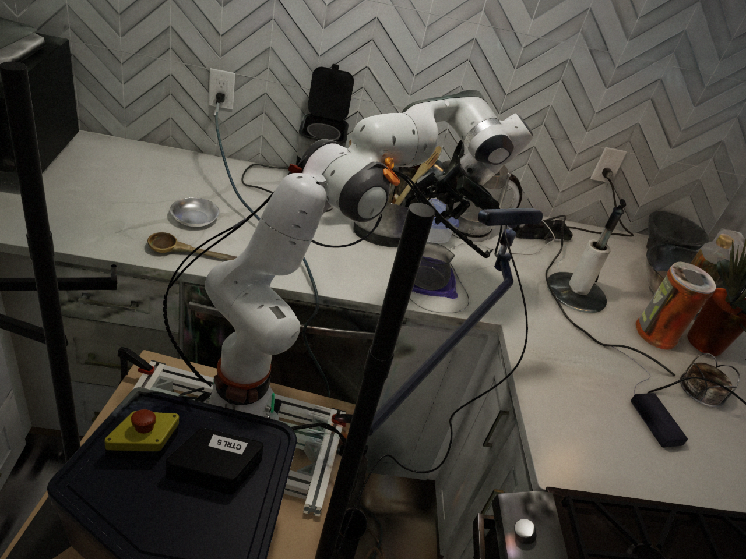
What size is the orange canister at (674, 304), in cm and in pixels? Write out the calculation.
Actual size ~ 25.0 cm
Opposite edges: (649, 343), (699, 268)
Apparent size = sqrt((699 - 649)**2 + (343 - 268)**2) = 90 px
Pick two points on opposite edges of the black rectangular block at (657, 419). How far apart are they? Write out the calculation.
Actual size ~ 14.7 cm
Opposite edges: (639, 393), (676, 445)
Apparent size = sqrt((676 - 639)**2 + (445 - 393)**2) = 64 px
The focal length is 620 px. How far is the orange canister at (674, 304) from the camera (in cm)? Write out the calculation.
Depth = focal length * actual size / apparent size = 620 * 25.0 / 90 = 172.2 cm
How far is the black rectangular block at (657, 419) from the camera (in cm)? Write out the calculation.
Depth = focal length * actual size / apparent size = 620 * 14.7 / 64 = 142.4 cm
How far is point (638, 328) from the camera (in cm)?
179.2
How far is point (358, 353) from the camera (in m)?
1.795
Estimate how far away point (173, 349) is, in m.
1.800
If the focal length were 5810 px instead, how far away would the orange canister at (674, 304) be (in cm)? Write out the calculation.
Depth = focal length * actual size / apparent size = 5810 * 25.0 / 90 = 1613.9 cm
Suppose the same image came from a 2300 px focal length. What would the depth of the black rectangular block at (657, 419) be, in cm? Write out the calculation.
Depth = focal length * actual size / apparent size = 2300 * 14.7 / 64 = 528.3 cm
